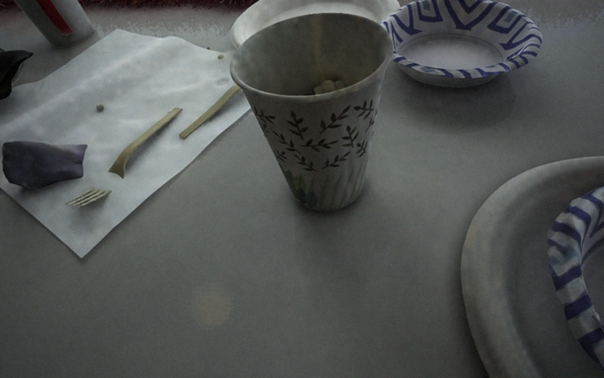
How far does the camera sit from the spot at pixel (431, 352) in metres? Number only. 0.177
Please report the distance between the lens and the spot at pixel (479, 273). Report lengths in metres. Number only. 0.182
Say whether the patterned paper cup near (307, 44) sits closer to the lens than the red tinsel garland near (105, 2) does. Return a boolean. true
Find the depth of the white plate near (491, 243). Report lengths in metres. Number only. 0.194
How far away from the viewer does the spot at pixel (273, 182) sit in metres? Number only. 0.273
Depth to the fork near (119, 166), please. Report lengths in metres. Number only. 0.301
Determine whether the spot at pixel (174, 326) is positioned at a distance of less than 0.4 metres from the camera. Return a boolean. true
